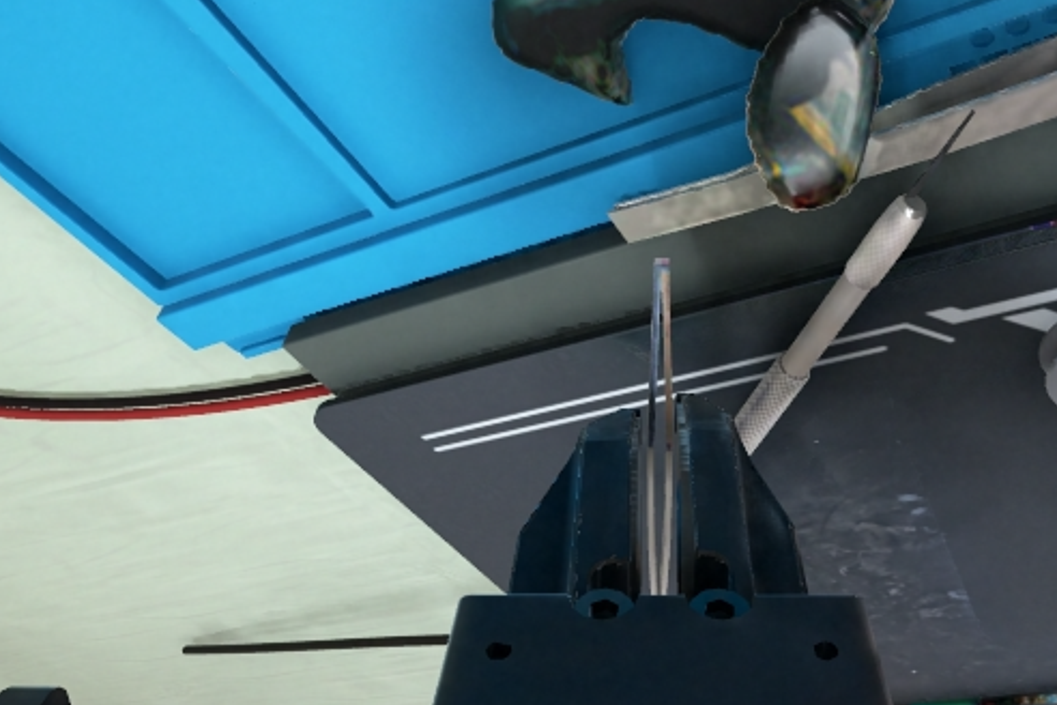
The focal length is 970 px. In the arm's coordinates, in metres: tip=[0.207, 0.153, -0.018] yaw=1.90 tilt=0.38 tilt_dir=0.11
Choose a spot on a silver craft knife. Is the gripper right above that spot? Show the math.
Silver craft knife: at (800, 364)
Where the gripper would land: (679, 217)
Gap right in the image ≈ 0.028 m
Gap up in the image ≈ -0.030 m
Image right, in the arm's axes = (cos(yaw), sin(yaw)) = (cos(1.90), sin(1.90)) = (-0.323, 0.946)
Image up, in the arm's axes = (-sin(yaw), cos(yaw)) = (-0.946, -0.323)
Move = gap right × image right + gap up × image up = 0.028 × (-0.323, 0.946) + (-0.030) × (-0.946, -0.323) = (0.019, 0.036) m
New position = tip + move = (0.207, 0.153) + (0.019, 0.036) = (0.226, 0.189) m
Distance to move = √(0.019² + 0.036²) = 0.041 m
Lined up (within 0.02 m)? 0.041 ≥ 0.02, so no
